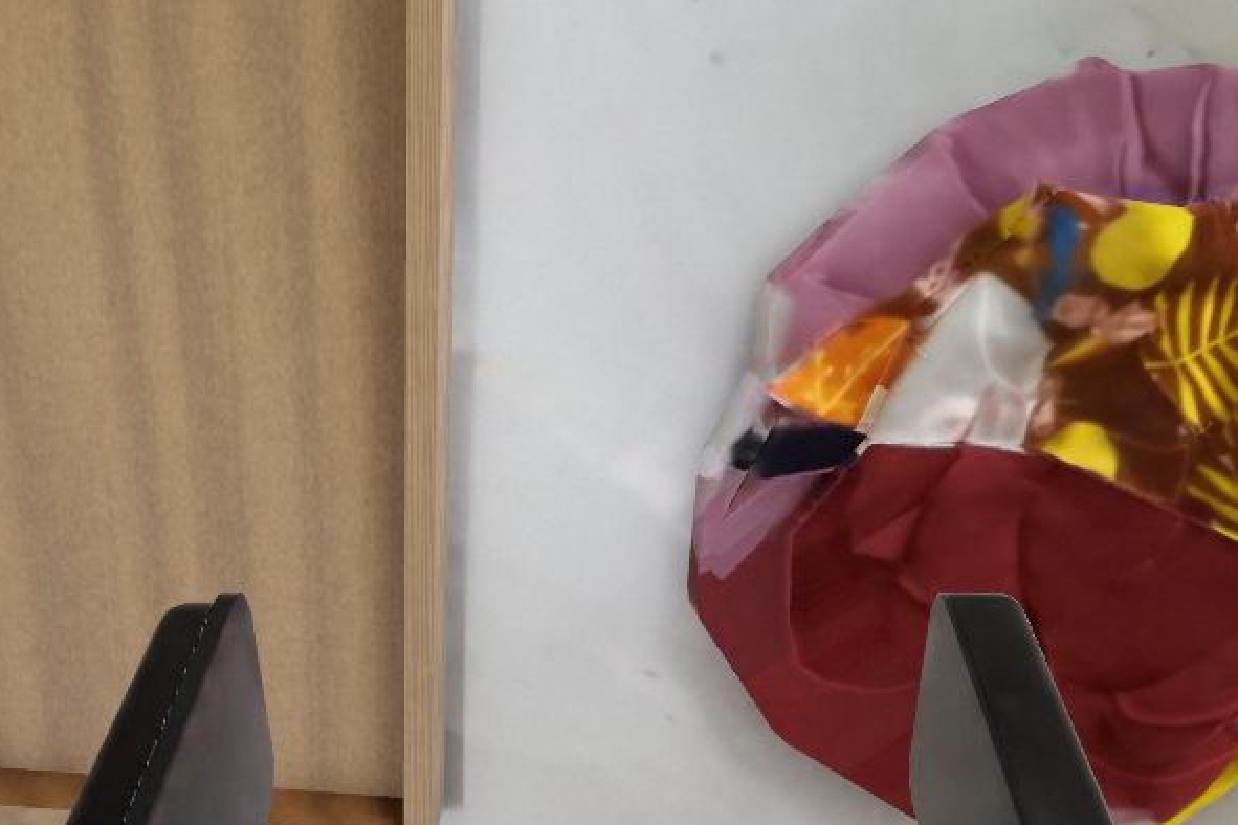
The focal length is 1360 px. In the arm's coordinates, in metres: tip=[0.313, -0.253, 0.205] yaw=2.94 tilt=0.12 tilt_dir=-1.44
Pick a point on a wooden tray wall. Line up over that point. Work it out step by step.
Wooden tray wall: at (419, 706)
Where the gripper would land: (637, 133)
Error right in the image ≈ -0.057 m
Error up in the image ≈ -0.154 m
Image right, in the arm's axes = (cos(yaw), sin(yaw)) = (cos(2.94), sin(2.94)) = (-0.980, 0.200)
Image up, in the arm's axes = (-sin(yaw), cos(yaw)) = (-0.200, -0.980)
Move = error right × image right + error up × image up = -0.057 × (-0.980, 0.200) + (-0.154) × (-0.200, -0.980) = (0.087, 0.140) m
Target = tip + move = (0.313, -0.253) + (0.087, 0.140) = (0.400, -0.113) m
Distance to move = √(0.087² + 0.140²) = 0.165 m
Already lined up (within 0.02 m)? 0.165 ≥ 0.02, so no
